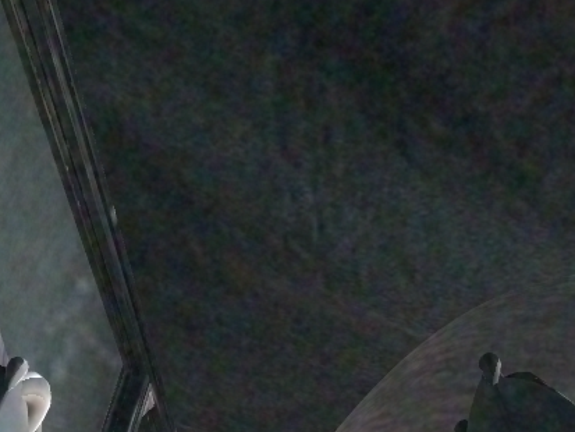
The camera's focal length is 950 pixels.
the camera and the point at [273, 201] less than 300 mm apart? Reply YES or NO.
NO
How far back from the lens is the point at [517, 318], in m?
Looks like 0.198 m.
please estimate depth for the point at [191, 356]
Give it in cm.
Approximately 76.5 cm.
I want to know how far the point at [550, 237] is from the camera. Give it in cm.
Depth: 57.7 cm.
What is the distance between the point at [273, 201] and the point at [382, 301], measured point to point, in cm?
Roughly 11.3 cm in a straight line.
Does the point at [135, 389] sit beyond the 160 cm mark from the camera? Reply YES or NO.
NO
